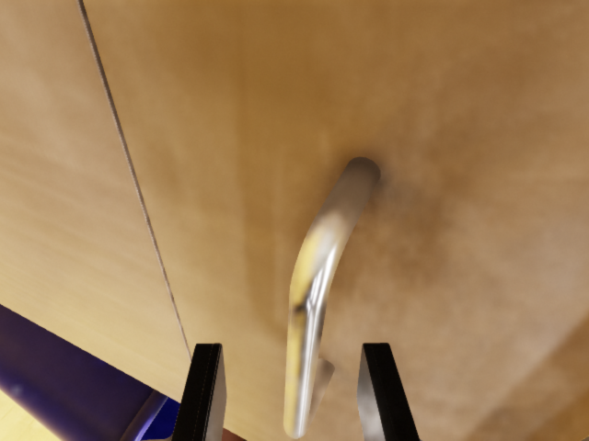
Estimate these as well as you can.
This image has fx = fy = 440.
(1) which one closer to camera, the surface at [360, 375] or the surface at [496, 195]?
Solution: the surface at [496, 195]
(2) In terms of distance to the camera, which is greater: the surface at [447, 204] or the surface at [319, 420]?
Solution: the surface at [319, 420]
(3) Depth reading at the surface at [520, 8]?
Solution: 0.067 m
